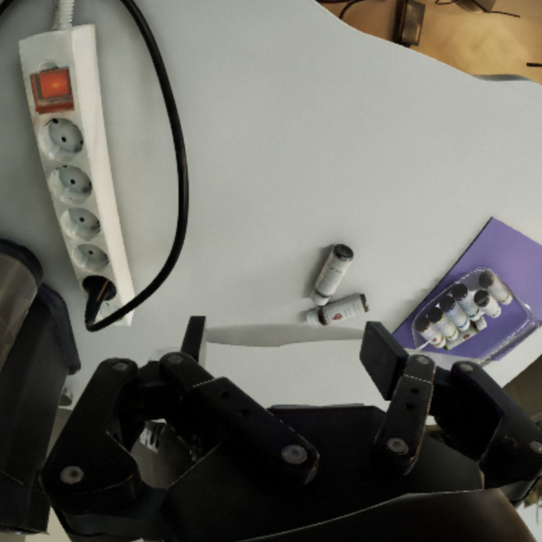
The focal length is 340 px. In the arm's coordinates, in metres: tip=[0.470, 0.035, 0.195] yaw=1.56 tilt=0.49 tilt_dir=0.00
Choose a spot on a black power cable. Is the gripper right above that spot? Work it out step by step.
Black power cable: at (159, 64)
Where the gripper would land: (265, 165)
Offset right in the image ≈ -0.082 m
Offset up in the image ≈ 0.095 m
Image right, in the arm's axes = (cos(yaw), sin(yaw)) = (cos(1.56), sin(1.56)) = (0.011, 1.000)
Image up, in the arm's axes = (-sin(yaw), cos(yaw)) = (-1.000, 0.011)
Move = offset right · image right + offset up · image up = -0.082 · (0.011, 1.000) + 0.095 · (-1.000, 0.011) = (-0.096, -0.081) m
Goal = tip + move = (0.470, 0.035) + (-0.096, -0.081) = (0.374, -0.046) m
Length of the move = √((-0.096)² + (-0.081)²) = 0.126 m
Lined up (within 0.02 m)? 0.126 ≥ 0.02, so no
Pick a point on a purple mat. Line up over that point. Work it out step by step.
Purple mat: at (502, 252)
Where the gripper would land: (265, 165)
Offset right in the image ≈ 0.319 m
Offset up in the image ≈ -0.070 m
Image right, in the arm's axes = (cos(yaw), sin(yaw)) = (cos(1.56), sin(1.56)) = (0.011, 1.000)
Image up, in the arm's axes = (-sin(yaw), cos(yaw)) = (-1.000, 0.011)
Move = offset right · image right + offset up · image up = 0.319 · (0.011, 1.000) + (-0.070) · (-1.000, 0.011) = (0.074, 0.318) m
Goal = tip + move = (0.470, 0.035) + (0.074, 0.318) = (0.544, 0.353) m
Length of the move = √(0.074² + 0.318²) = 0.326 m
Lined up before the move (within 0.02 m)? 0.326 ≥ 0.02, so no
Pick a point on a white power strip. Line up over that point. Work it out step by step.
White power strip: at (62, 93)
Where the gripper would land: (265, 165)
Offset right in the image ≈ -0.153 m
Offset up in the image ≈ 0.084 m
Image right, in the arm's axes = (cos(yaw), sin(yaw)) = (cos(1.56), sin(1.56)) = (0.011, 1.000)
Image up, in the arm's axes = (-sin(yaw), cos(yaw)) = (-1.000, 0.011)
Move = offset right · image right + offset up · image up = -0.153 · (0.011, 1.000) + 0.084 · (-1.000, 0.011) = (-0.086, -0.152) m
Goal = tip + move = (0.470, 0.035) + (-0.086, -0.152) = (0.384, -0.117) m
Length of the move = √((-0.086)² + (-0.152)²) = 0.175 m
Lined up before the move (within 0.02 m)? 0.175 ≥ 0.02, so no
